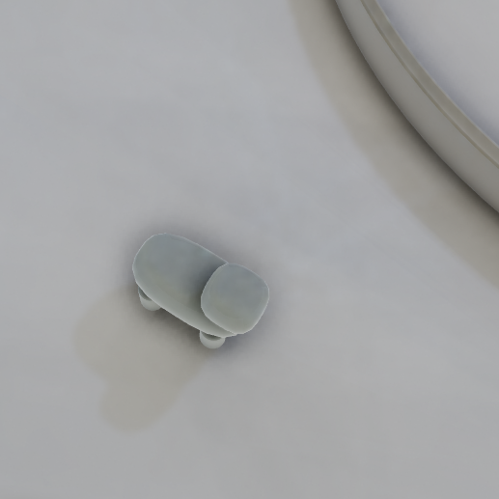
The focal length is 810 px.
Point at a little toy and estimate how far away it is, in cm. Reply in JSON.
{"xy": [185, 263], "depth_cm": 24.3}
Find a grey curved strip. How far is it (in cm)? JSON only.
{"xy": [483, 163], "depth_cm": 26.3}
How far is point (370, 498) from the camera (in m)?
0.242
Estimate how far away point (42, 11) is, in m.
0.319
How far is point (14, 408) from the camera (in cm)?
25.8
